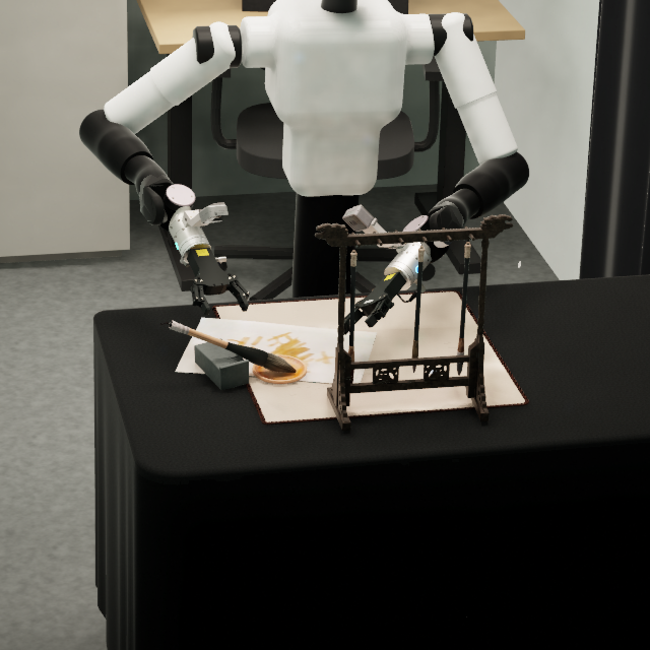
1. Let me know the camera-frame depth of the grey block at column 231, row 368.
4.15 m.
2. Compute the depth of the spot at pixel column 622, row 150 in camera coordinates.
5.55 m.
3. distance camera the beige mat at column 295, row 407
4.10 m.
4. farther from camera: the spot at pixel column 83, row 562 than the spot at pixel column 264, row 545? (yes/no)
Yes.
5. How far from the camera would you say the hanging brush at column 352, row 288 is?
4.00 m.
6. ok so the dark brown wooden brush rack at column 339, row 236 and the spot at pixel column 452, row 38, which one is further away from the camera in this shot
The spot at pixel column 452, row 38.
